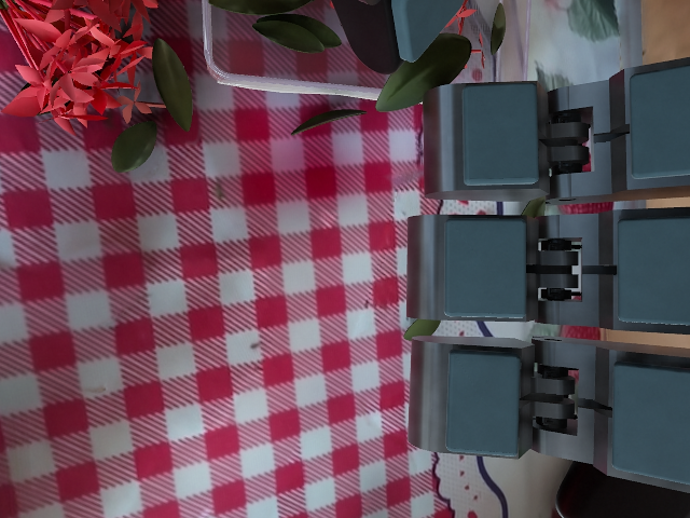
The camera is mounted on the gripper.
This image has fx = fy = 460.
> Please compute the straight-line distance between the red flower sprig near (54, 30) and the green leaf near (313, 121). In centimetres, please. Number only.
7
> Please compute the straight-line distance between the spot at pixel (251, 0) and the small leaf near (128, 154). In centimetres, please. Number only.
6
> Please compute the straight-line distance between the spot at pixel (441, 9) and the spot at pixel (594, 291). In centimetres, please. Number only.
7
